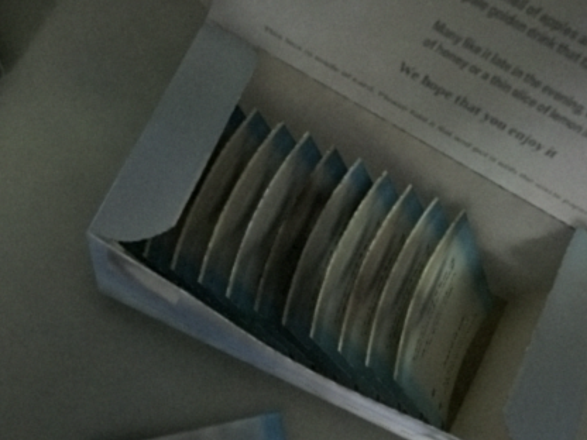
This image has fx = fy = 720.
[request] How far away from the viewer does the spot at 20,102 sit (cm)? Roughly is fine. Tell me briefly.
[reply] About 26 cm.
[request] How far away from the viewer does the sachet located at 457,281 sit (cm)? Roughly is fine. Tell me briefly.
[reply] About 22 cm.
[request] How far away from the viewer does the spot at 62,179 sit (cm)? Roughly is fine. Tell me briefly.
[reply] About 26 cm.
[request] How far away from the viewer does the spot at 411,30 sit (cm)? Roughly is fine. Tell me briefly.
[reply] About 17 cm.
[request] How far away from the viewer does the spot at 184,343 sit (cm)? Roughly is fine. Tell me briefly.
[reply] About 25 cm.
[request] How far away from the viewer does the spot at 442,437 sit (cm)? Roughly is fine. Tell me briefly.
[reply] About 18 cm.
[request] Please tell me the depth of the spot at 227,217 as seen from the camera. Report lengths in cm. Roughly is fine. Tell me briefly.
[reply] Roughly 20 cm.
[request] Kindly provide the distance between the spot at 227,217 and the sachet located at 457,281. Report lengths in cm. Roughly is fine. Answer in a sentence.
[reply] It's about 8 cm.
